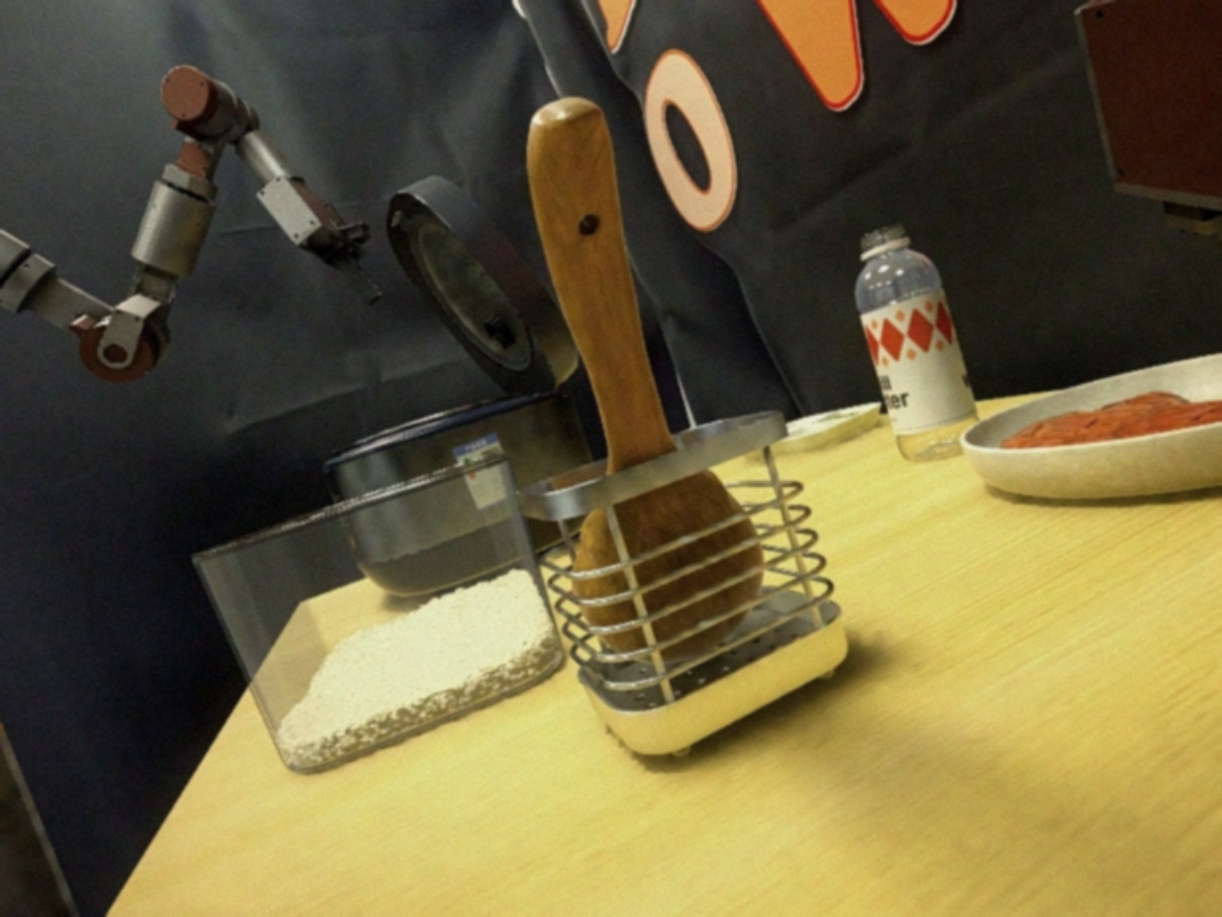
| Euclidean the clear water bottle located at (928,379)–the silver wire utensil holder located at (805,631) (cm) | 34 |
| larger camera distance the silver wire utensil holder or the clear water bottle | clear water bottle |
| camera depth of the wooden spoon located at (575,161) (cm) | 16 |
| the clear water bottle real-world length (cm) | 19 |
